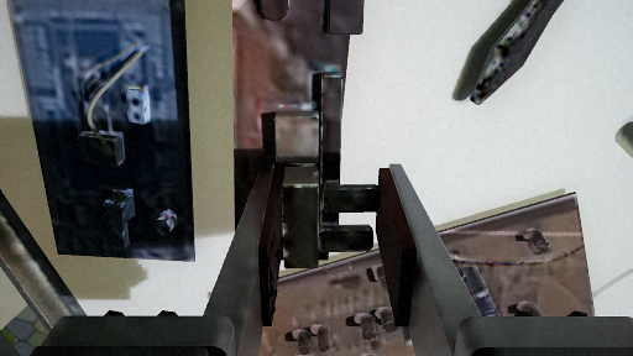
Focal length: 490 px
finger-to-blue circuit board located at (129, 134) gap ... 7.8 centimeters.
